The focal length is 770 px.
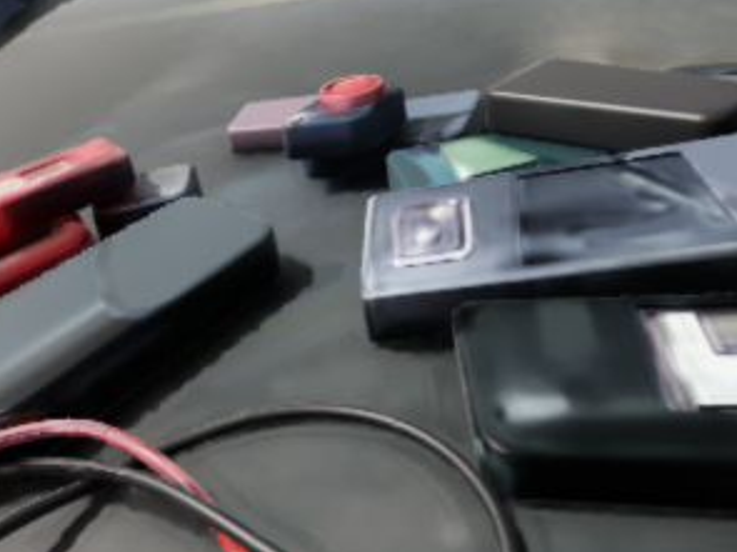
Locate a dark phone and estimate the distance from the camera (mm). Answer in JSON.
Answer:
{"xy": [638, 118], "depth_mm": 237}

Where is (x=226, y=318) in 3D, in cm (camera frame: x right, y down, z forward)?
(-4.3, 1.3, 22.5)

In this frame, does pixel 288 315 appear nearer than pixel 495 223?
No

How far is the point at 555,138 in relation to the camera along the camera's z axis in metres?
0.259

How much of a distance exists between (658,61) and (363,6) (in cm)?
28.2

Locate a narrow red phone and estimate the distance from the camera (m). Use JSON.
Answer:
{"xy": [18, 196], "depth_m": 0.246}

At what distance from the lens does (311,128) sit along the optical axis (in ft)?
0.936

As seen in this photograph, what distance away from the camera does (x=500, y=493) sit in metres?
0.154

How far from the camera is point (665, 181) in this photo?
0.209 metres

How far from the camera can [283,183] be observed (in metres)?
0.316

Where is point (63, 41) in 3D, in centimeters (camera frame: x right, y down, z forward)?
(-28.9, -22.3, 70.5)

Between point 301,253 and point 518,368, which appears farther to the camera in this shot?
point 301,253

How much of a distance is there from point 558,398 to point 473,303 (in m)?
0.040

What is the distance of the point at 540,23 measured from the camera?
18.37 inches

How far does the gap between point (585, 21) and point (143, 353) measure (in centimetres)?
35.1

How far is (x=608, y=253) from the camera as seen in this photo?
0.641 ft

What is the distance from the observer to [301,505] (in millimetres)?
160

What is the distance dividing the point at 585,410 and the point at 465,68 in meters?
0.291

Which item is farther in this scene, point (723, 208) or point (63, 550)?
point (723, 208)
